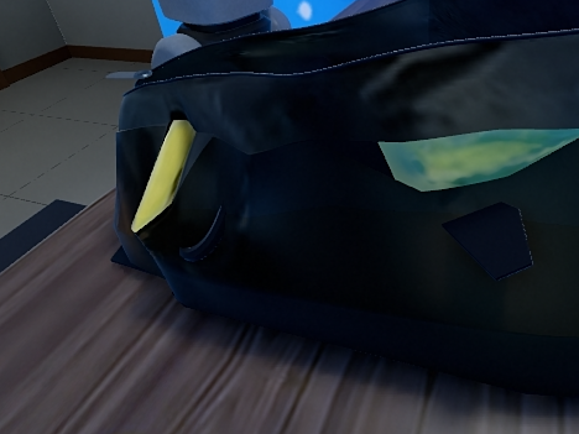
What's the spatial distance between the surface at (542,432) and the surface at (21,341)? Report lengths in centimeters.
31.6 centimetres or so.
Range to the surface at (167,194)? Report lengths in centimeters.
I'd estimate 26.8 centimetres.
Looking at this photo, what's the depth of the surface at (542,432)? Report lengths in centimeters.
21.0 centimetres.
I wonder if the surface at (330,308) is further away from the camera than the surface at (21,341).
no
Tell me if the surface at (3,386) is beyond 50 centimetres from the camera.
no
